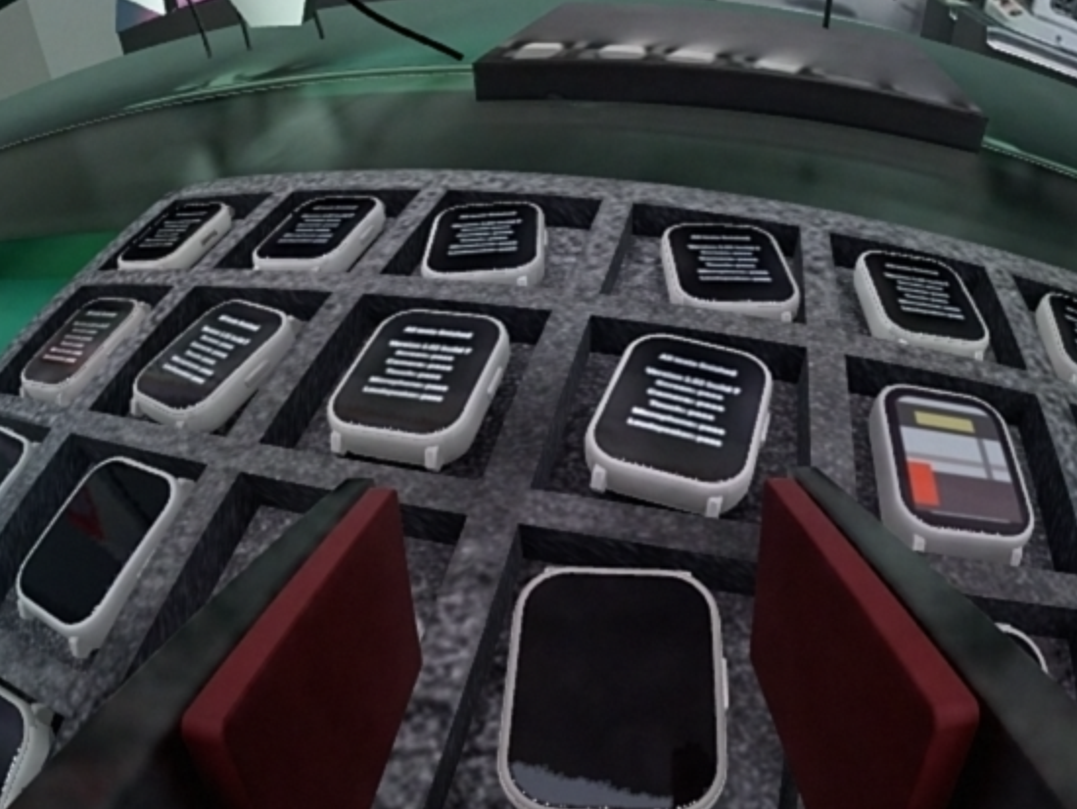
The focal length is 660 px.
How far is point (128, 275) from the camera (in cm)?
20.4
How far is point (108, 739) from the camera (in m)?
0.028
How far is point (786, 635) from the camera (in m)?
0.062
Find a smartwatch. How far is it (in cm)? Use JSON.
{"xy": [643, 762], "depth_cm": 10.0}
